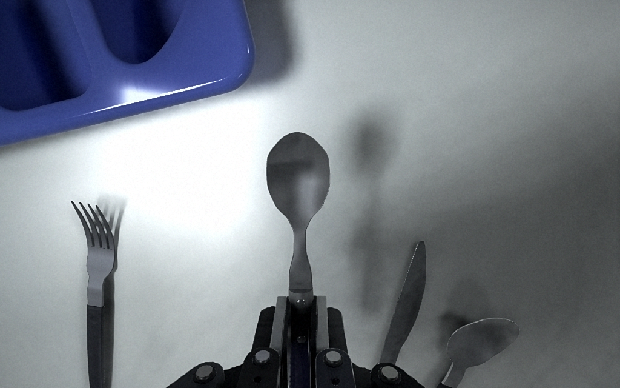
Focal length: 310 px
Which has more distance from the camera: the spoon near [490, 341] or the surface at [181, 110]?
The spoon near [490, 341]
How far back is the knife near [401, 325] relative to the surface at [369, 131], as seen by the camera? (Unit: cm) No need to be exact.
3 cm
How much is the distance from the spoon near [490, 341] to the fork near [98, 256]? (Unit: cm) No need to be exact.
30 cm
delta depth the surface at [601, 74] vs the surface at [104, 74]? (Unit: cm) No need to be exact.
4 cm
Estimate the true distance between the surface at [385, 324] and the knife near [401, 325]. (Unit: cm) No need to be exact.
1 cm
